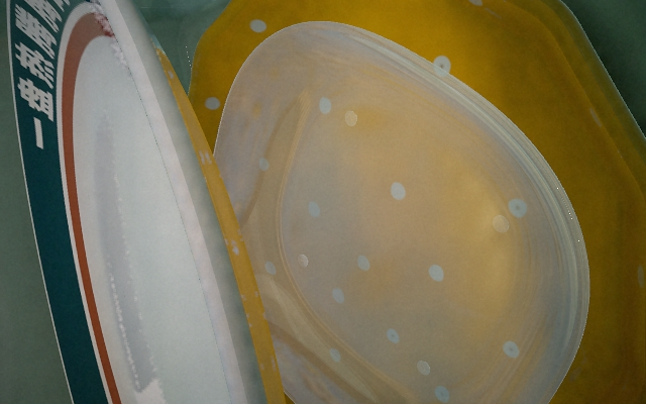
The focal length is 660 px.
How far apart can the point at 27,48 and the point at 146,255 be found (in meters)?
0.068

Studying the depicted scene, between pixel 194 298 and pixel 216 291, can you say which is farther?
pixel 194 298

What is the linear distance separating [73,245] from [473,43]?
0.458 feet

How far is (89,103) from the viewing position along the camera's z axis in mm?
170

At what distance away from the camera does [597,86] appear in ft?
0.504

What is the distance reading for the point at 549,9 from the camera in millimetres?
156

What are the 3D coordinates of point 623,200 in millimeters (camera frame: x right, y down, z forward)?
(77, 0, 169)

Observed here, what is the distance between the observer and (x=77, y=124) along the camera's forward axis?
0.603 ft

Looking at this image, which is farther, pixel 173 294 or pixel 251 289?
pixel 173 294

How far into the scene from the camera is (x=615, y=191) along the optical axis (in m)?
0.171

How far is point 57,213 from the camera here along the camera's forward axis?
0.213 meters

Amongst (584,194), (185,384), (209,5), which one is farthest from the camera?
(209,5)

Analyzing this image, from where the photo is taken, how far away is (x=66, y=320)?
0.223 metres

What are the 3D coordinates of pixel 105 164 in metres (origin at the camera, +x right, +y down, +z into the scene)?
(-0.057, -0.010, 0.173)

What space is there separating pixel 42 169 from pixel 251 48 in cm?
8.7

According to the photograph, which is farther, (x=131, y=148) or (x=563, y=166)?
(x=563, y=166)

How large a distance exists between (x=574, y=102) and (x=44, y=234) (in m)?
0.168

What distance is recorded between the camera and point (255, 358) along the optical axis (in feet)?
0.234

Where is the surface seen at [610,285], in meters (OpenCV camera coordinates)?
(0.078, 0.023, 0.180)

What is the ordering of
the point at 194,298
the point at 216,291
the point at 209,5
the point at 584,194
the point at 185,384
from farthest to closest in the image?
the point at 209,5, the point at 584,194, the point at 185,384, the point at 194,298, the point at 216,291

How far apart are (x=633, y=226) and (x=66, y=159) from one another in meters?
0.159

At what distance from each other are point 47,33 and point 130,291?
0.228 feet

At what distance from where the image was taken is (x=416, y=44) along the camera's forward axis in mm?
203
